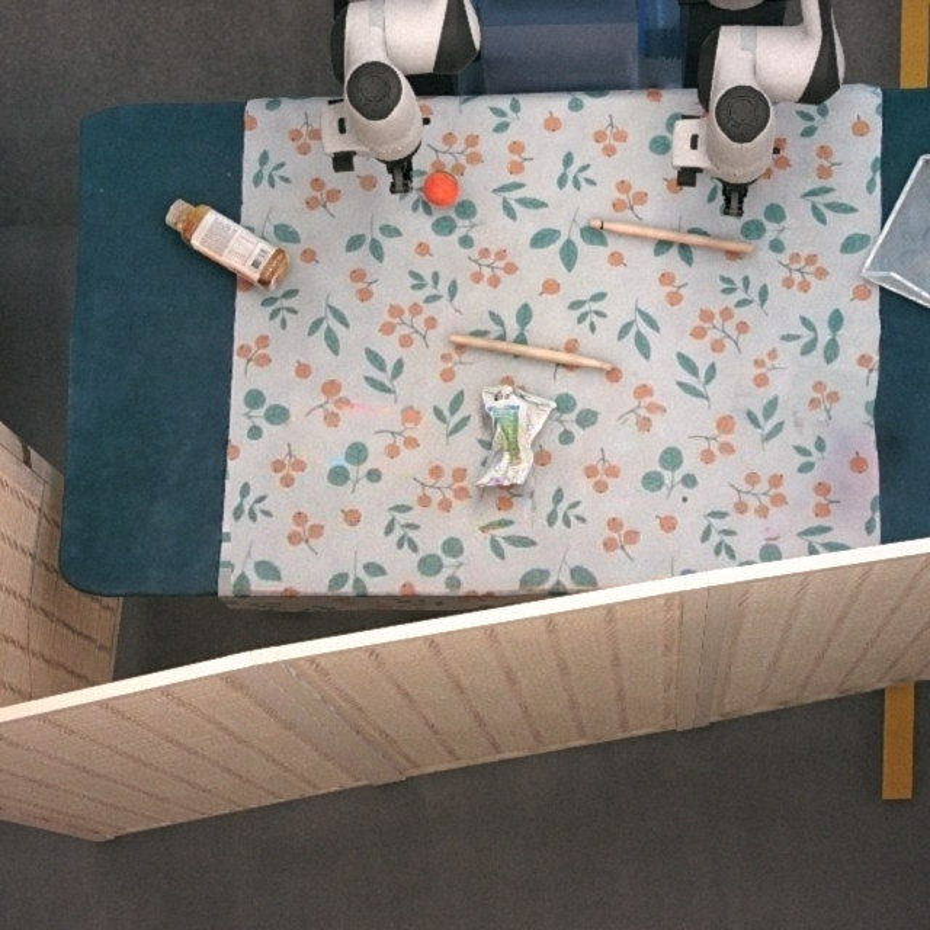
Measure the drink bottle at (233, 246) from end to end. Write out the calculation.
Actual size ≈ 17.2 cm
Endpoints: (178, 213), (283, 275)
Size in pixels = sqrt((283 - 178)^2 + (275 - 213)^2) = 122 px
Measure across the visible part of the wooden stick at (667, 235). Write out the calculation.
Actual size ≈ 23.6 cm
Endpoints: (588, 222), (752, 249)
Size in pixels = sqrt((752 - 588)^2 + (249 - 222)^2) = 166 px
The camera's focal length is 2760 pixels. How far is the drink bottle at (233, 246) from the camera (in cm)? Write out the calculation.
Distance = focal length * actual size / size in pixels = 2760 * 17.2 / 122 = 389.1 cm
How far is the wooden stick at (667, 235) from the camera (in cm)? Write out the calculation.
Distance = focal length * actual size / size in pixels = 2760 * 23.6 / 166 = 392.4 cm
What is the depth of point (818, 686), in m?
4.332
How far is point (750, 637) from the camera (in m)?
3.481
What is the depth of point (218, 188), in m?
3.987
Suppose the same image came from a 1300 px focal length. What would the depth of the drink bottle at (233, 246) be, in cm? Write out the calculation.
Distance = focal length * actual size / size in pixels = 1300 * 17.2 / 122 = 183.3 cm
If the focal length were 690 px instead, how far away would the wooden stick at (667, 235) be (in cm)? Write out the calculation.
Distance = focal length * actual size / size in pixels = 690 * 23.6 / 166 = 98.1 cm
